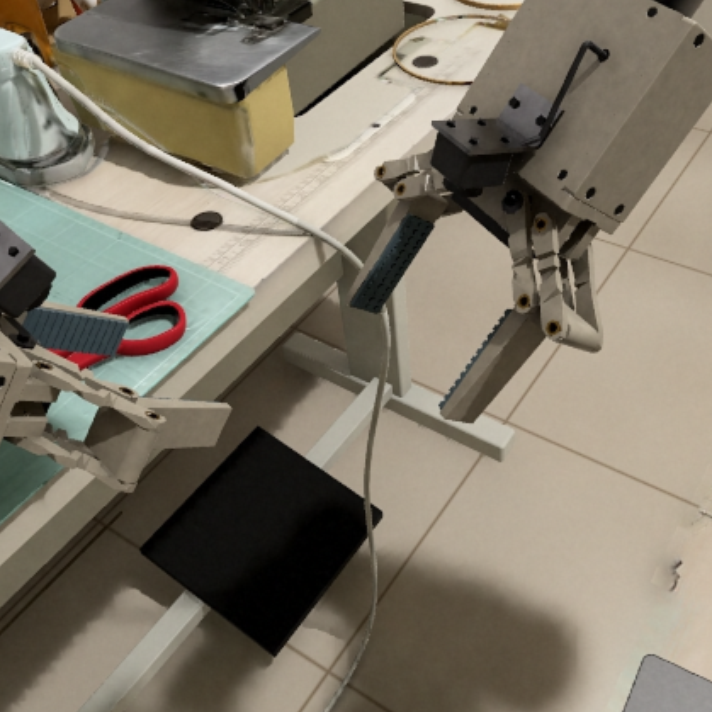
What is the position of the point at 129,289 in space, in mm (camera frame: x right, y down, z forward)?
(-168, -49, 633)

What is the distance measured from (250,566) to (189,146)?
746mm

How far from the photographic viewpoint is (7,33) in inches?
27.65

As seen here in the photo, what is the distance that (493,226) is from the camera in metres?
0.360

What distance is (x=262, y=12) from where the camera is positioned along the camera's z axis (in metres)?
0.727

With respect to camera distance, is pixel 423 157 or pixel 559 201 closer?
pixel 559 201

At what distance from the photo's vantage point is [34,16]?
86.6 centimetres

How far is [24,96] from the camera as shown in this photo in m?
0.705

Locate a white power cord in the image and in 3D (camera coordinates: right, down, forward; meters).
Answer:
(298, 225), at (-0.045, -0.102, 0.658)

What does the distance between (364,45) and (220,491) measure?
0.764 meters

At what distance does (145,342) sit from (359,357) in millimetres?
969

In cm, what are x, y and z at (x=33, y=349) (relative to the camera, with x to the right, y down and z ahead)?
(-12.3, -0.3, 32.6)

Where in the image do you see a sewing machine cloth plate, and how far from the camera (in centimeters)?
[150,38], 71.5 centimeters

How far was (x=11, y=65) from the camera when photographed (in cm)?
68.7

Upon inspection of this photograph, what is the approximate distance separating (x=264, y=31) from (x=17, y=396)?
49.4cm

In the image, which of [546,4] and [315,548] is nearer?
[546,4]

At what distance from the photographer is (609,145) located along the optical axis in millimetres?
315

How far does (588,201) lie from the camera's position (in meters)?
0.329

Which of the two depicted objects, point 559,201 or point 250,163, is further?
point 250,163

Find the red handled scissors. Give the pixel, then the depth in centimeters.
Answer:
(94, 299), 60.7 centimeters
